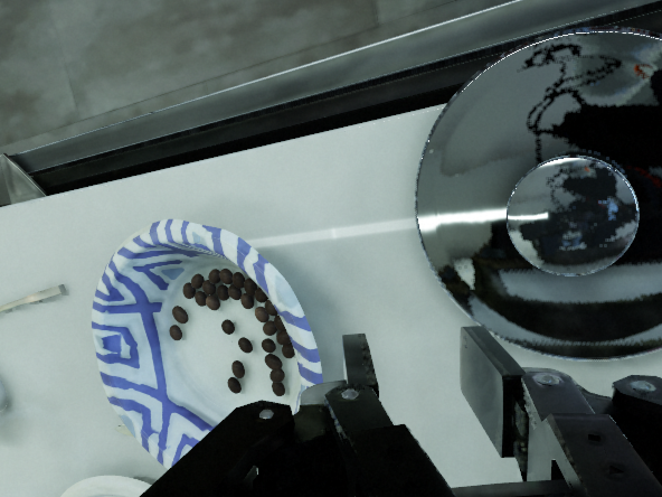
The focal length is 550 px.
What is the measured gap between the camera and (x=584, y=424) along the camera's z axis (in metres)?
0.096

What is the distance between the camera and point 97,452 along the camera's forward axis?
0.410 metres

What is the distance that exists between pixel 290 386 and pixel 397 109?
16.4cm

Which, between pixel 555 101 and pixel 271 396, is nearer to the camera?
pixel 555 101

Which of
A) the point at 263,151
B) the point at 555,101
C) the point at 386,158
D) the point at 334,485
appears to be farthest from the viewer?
the point at 263,151

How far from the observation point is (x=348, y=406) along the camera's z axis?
11.5 centimetres

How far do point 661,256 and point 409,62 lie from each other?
0.521ft

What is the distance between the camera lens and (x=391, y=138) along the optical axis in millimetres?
250

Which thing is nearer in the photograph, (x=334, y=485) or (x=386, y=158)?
(x=334, y=485)

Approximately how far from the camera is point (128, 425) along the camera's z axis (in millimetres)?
323

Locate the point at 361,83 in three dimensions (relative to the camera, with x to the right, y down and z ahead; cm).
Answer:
(1.7, -9.2, 30.7)

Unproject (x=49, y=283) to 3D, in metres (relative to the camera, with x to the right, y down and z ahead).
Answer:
(-0.198, 0.025, 0.388)

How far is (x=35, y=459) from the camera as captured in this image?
45.1 centimetres

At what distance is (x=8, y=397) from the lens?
448mm

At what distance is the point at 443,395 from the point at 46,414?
0.326 metres

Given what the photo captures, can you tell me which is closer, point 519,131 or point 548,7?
point 519,131

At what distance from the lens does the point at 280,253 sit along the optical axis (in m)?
0.292

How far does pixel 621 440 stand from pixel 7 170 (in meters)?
0.482

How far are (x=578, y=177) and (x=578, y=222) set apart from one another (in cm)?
1.5

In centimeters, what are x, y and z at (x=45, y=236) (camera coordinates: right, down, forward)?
(-19.6, -0.8, 37.8)

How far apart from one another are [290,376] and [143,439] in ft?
0.319

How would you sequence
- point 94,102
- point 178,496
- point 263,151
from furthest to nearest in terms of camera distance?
point 94,102
point 263,151
point 178,496

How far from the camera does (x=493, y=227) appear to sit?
22.0 cm
